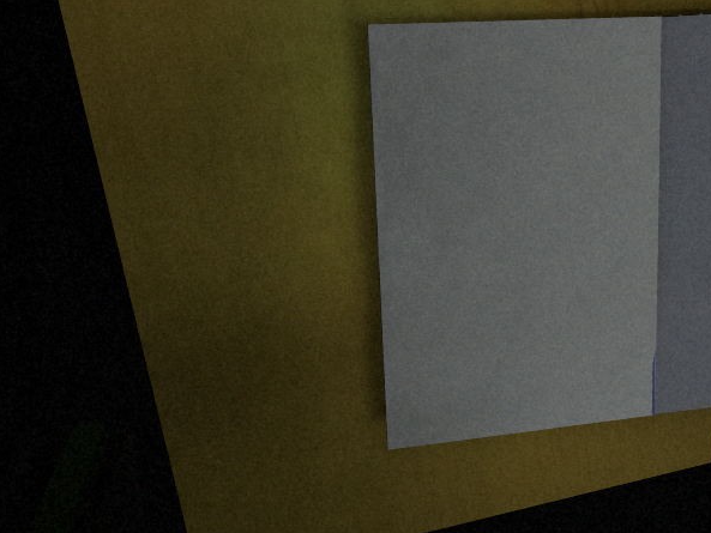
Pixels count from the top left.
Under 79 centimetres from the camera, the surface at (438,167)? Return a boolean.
true
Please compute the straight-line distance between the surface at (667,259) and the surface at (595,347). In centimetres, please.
7.0 centimetres
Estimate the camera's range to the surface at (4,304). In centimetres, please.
118.5 centimetres
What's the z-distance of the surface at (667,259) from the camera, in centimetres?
59.8 centimetres
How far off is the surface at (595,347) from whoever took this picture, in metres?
0.598 metres
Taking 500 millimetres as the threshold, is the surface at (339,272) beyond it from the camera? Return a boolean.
true
